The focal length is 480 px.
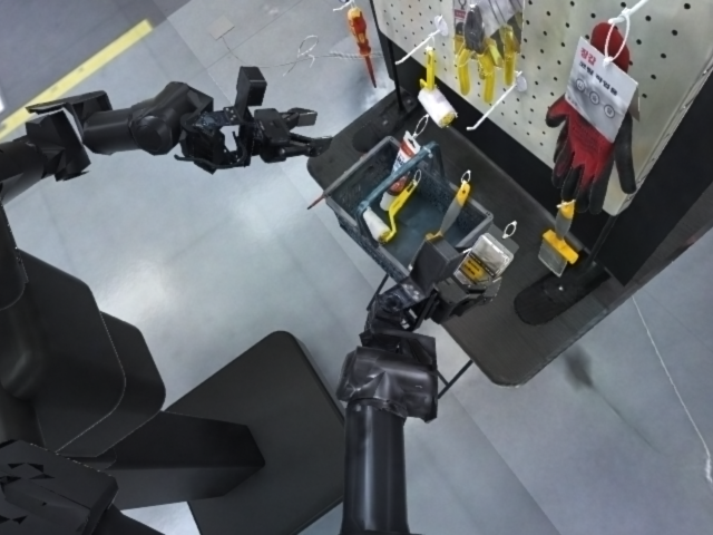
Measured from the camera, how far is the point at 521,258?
3.380ft

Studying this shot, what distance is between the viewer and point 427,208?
3.664 ft

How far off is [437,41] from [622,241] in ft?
1.566

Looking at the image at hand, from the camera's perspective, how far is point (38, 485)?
38.7cm

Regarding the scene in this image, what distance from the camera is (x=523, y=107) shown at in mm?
753

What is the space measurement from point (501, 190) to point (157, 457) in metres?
0.940

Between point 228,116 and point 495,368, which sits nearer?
point 228,116

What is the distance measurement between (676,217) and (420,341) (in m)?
0.407

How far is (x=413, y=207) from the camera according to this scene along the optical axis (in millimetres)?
1125

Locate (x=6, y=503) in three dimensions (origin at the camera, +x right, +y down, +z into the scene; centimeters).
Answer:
(-27.9, 18.7, 36.8)

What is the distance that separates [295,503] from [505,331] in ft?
2.850

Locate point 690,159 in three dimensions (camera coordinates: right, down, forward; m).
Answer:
(0.411, -0.133, 0.609)

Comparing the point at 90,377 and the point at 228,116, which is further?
the point at 228,116

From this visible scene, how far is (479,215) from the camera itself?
3.100ft

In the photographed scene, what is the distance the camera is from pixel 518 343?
0.967 m

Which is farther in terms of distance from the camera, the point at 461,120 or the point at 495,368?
the point at 461,120

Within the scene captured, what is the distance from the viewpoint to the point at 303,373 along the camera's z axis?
5.125 feet
